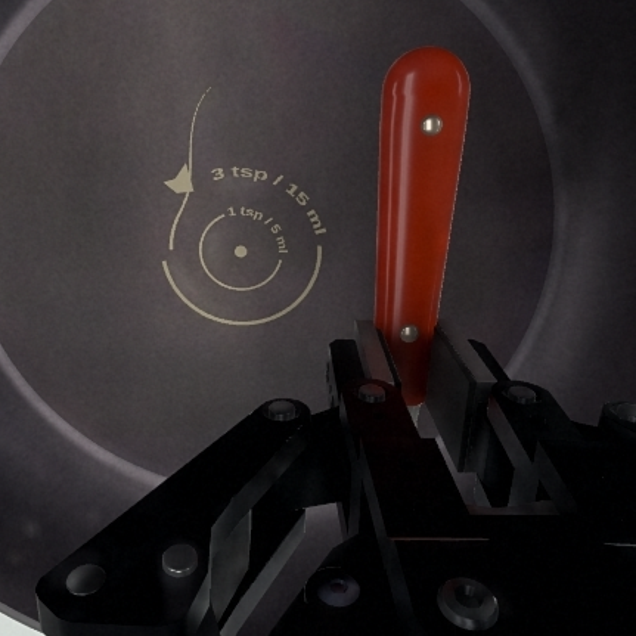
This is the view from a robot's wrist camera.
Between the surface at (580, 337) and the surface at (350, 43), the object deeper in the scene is the surface at (580, 337).
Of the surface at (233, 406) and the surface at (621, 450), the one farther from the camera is the surface at (233, 406).
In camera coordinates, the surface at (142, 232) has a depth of 24 cm.
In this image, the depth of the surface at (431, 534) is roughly 8 cm.
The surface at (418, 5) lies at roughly 21 cm from the camera.
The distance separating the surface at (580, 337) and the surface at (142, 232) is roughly 17 cm.
